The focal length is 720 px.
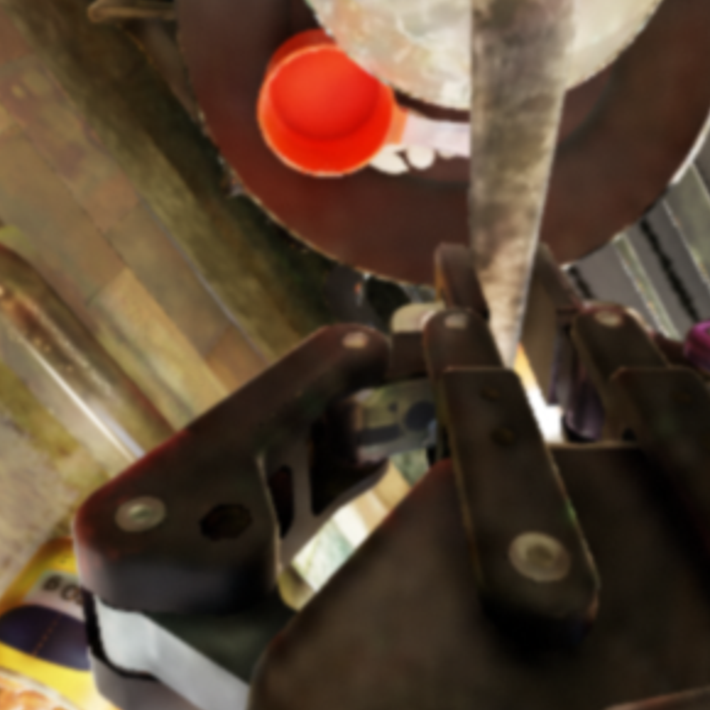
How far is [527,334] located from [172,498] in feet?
0.310

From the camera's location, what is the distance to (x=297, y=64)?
11.14 inches

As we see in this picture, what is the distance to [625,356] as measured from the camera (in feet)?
0.380

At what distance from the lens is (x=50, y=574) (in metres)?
0.335

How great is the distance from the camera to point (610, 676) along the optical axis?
0.238 ft

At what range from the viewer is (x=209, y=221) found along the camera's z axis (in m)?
0.440

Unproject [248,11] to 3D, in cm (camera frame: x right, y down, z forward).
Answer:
(-4.4, -14.3, 27.8)

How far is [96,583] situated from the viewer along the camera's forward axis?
88 millimetres

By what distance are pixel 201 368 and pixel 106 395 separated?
133mm

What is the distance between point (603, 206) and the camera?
27.6 cm

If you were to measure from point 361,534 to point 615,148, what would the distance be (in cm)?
32.9

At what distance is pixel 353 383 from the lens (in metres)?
0.117

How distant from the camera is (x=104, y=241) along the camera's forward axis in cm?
40.8

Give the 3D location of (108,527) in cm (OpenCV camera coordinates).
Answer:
(-2.7, 1.8, 8.7)

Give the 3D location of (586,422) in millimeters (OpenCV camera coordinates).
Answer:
(42, 11, 133)
